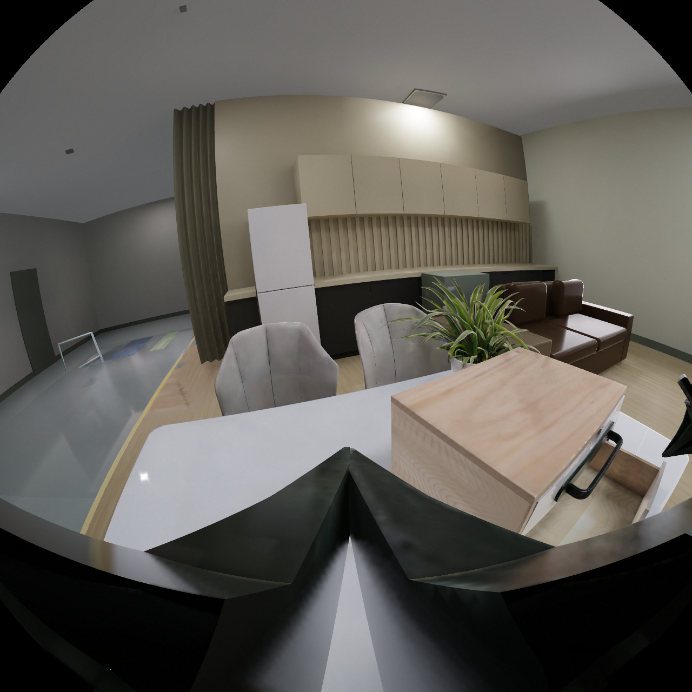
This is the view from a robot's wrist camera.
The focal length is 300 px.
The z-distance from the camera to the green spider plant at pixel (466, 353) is 73.7 centimeters.
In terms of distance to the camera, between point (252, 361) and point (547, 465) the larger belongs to point (252, 361).
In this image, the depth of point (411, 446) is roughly 41.0 centimeters.
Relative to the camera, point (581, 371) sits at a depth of 42.5 centimeters.
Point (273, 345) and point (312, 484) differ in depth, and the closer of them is point (312, 484).
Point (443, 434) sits 33.5 centimeters from the camera.
